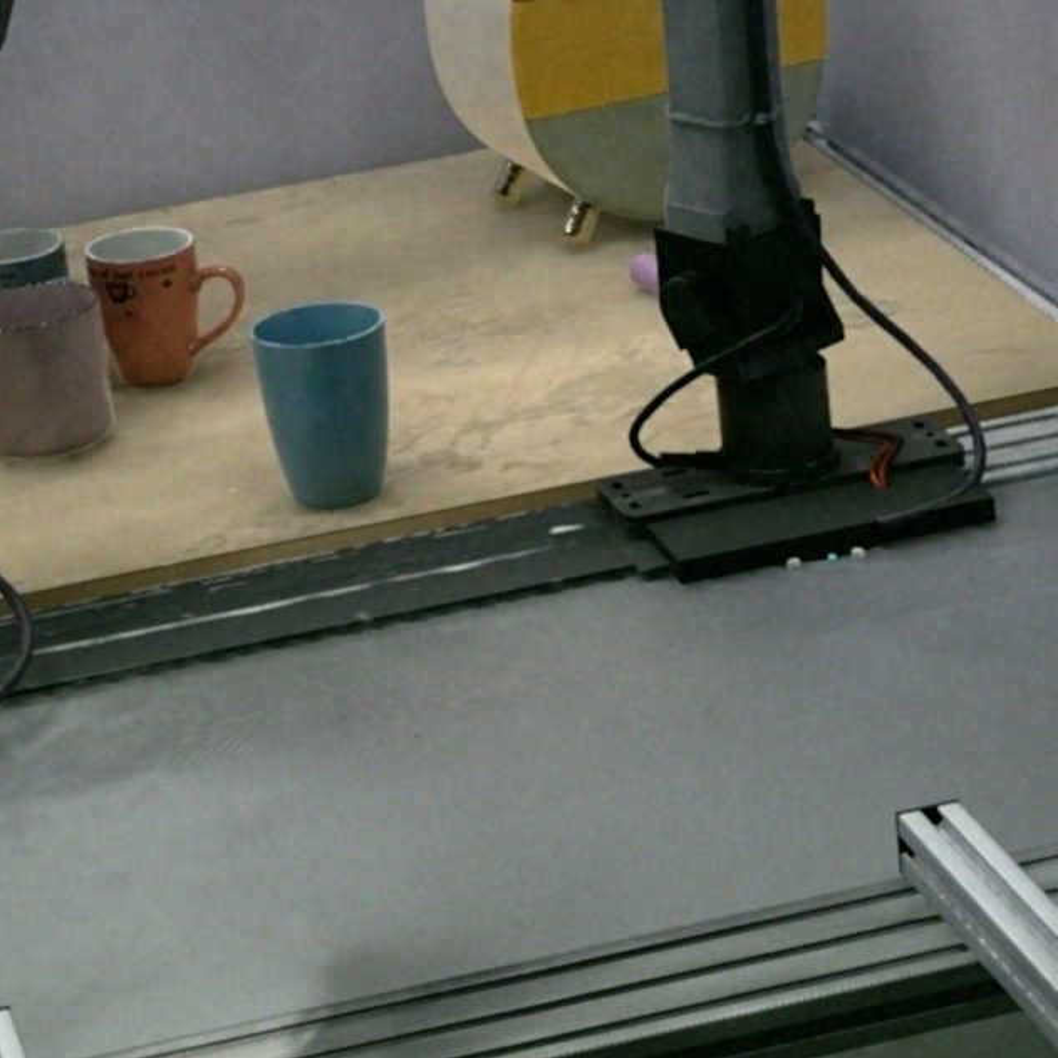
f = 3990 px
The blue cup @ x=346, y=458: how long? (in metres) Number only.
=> 0.12
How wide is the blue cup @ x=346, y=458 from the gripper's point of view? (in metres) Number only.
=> 0.07
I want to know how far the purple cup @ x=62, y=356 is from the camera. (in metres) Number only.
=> 2.41
